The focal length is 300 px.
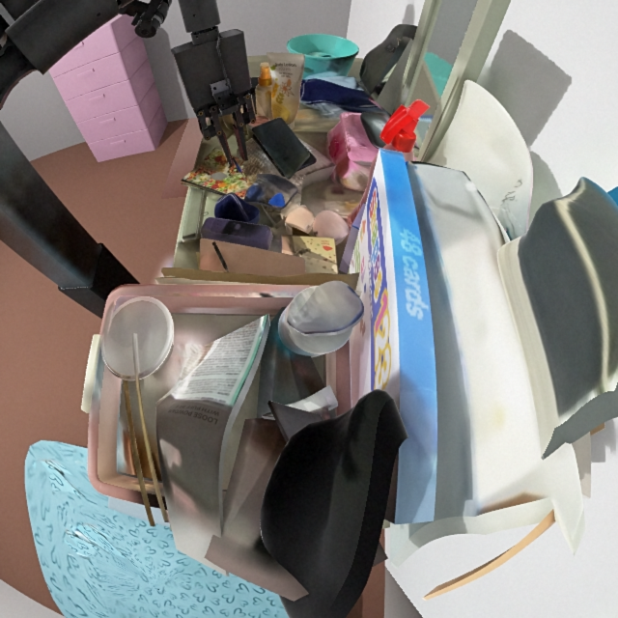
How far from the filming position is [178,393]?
0.792ft

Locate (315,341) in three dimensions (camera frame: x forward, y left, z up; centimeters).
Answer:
(23.4, -0.5, -2.5)

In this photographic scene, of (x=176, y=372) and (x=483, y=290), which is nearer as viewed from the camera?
(x=483, y=290)

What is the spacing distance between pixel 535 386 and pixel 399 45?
59.6 cm

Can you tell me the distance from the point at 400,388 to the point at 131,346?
23.6cm

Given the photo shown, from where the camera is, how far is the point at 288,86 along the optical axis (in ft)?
1.526

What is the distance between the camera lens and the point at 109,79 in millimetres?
1293

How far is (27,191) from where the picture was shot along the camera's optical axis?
424 millimetres

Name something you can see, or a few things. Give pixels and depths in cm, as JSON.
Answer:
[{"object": "grey printed packaging", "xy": [209, 383], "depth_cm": 23.7}]

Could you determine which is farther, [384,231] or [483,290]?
[384,231]

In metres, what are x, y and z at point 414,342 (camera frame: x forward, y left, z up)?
(0.163, -0.060, -0.019)

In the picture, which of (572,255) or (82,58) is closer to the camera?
(572,255)

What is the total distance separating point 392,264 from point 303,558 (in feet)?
0.609

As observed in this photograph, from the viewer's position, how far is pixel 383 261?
211 millimetres

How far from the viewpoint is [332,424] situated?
150mm

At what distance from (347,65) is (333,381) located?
2.510 feet

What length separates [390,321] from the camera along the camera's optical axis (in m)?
0.183

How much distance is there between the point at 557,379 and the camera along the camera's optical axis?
10.8 centimetres
